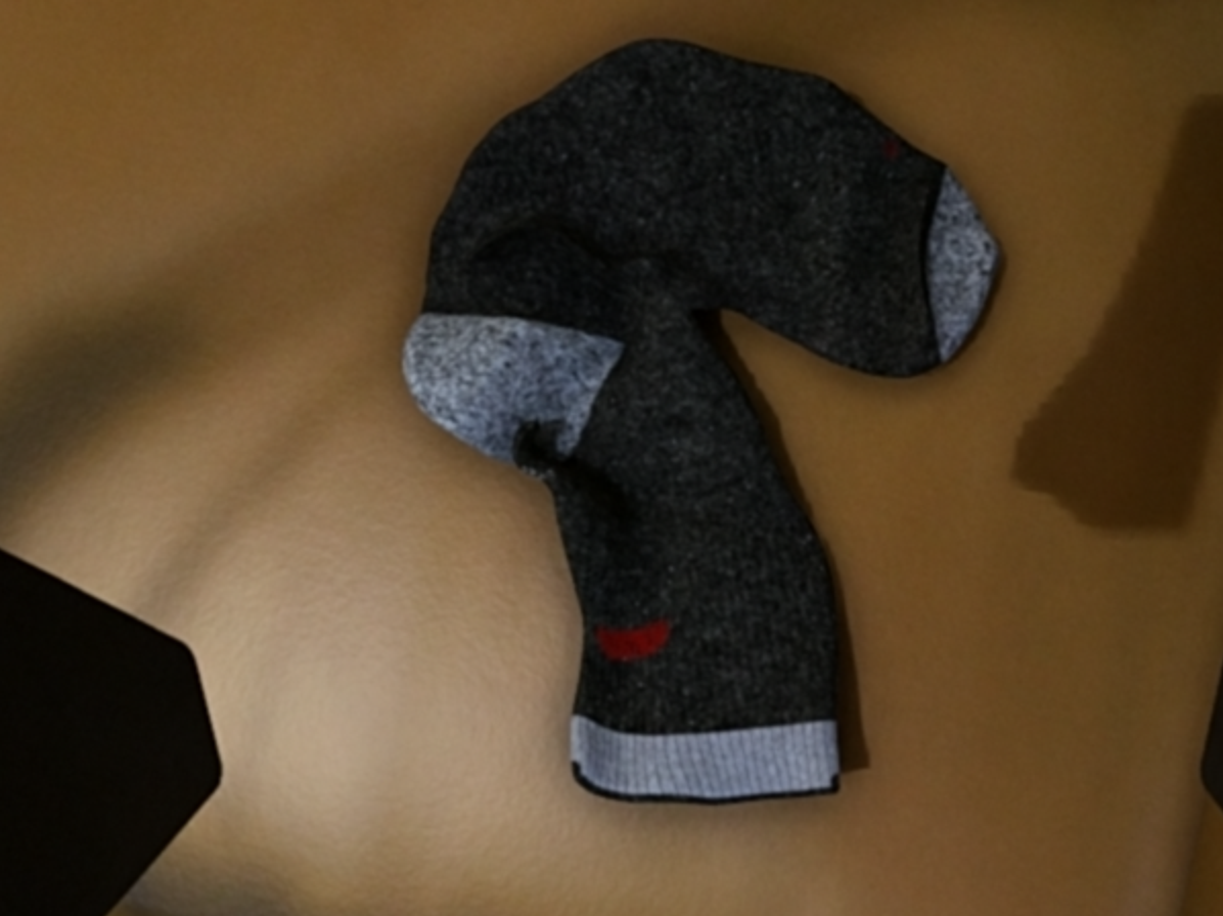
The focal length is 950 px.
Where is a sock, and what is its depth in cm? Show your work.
Location: (598, 227)
Edges: (570, 725), (770, 65)
Size in the image = sqrt((770 - 570)^2 + (725 - 65)^2) = 690 px
Actual size: about 18.0 cm
Distance from the camera = focal length * actual size / size in the image = 950 * 18.0 / 690 = 24.8 cm
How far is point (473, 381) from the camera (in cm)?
24.3
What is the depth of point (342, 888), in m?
0.268
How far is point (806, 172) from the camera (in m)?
0.251
